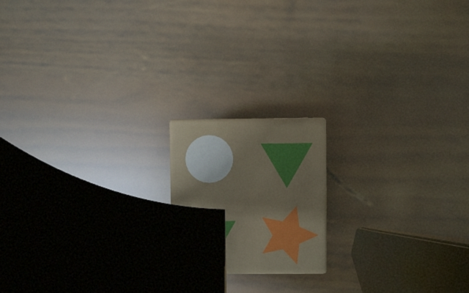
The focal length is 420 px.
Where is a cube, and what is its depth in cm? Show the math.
Pixel: (220, 157)
Endpoints: (170, 197), (326, 195)
Size in the image = sqrt((326 - 170)^2 + (197 - 195)^2) = 156 px
Physical size: about 4.9 cm
Depth = focal length * physical size / size in the image = 420 * 4.9 / 156 = 13.2 cm
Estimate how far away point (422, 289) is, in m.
0.087
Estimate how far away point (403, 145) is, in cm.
18.0
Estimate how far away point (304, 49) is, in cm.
17.9
